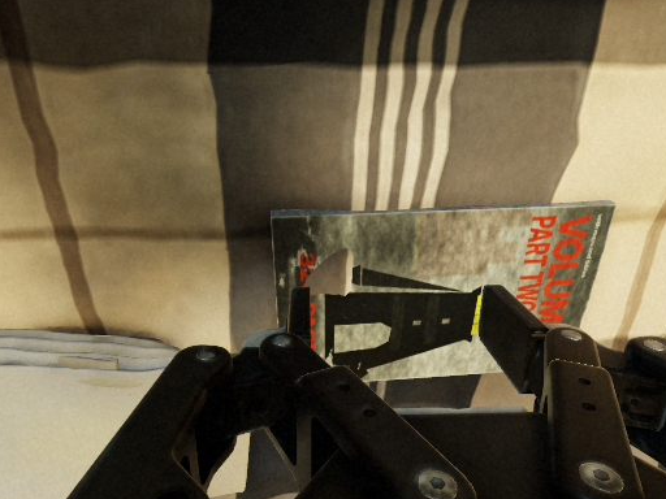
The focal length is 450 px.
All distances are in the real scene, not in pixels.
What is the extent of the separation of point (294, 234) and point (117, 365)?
0.12 metres

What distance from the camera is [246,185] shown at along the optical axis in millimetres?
208

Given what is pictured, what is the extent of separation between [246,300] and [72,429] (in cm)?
12.3

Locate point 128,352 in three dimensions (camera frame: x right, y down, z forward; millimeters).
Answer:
(-109, 55, 239)

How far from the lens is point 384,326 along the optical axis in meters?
0.24

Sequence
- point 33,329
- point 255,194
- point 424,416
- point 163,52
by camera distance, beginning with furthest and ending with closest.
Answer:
point 33,329 → point 255,194 → point 163,52 → point 424,416

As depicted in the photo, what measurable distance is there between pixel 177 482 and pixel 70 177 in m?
0.17

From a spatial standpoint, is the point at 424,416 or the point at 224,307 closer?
the point at 424,416

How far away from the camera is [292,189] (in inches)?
8.35

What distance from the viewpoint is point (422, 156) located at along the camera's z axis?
8.25 inches

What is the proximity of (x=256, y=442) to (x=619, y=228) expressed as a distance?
0.26m

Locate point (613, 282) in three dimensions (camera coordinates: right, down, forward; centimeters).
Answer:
(16.0, 1.9, 26.0)

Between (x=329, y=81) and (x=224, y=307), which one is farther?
(x=224, y=307)

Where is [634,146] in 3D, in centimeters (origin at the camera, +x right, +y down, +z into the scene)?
(14.4, -5.0, 21.8)

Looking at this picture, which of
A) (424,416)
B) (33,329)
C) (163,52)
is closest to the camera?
(424,416)

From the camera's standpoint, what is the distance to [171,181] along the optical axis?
204 millimetres

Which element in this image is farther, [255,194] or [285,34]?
[255,194]

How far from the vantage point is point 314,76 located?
192mm

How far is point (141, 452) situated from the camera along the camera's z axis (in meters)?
0.08

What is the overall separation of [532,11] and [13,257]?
0.26 m

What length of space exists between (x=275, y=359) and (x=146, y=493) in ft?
0.14

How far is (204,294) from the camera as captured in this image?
23.7cm

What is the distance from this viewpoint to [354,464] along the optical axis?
7.7cm
